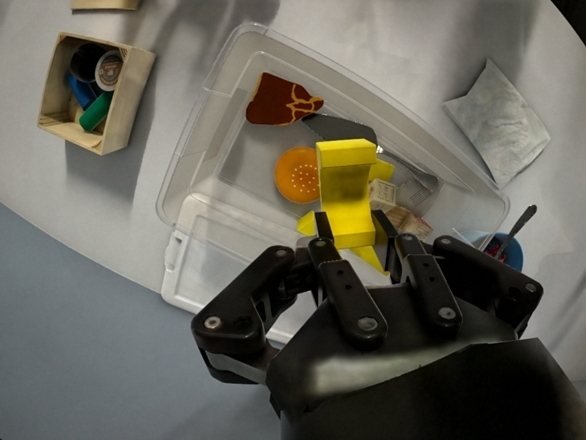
The actual distance between the silver spoon at <519, 225> and the toy steak at <274, 103> is close to 36.3 cm.
By my estimate, the toy steak at <274, 103> is 30.1 cm from the camera.
The camera depth at the silver spoon at <519, 225> is 30.1 cm.
Between the crumpled white square at <481, 118> and the yellow bridge block at <340, 196>, the distance is 30.0 cm.
The yellow bridge block at <340, 196> appears at a camera distance of 16.9 cm.
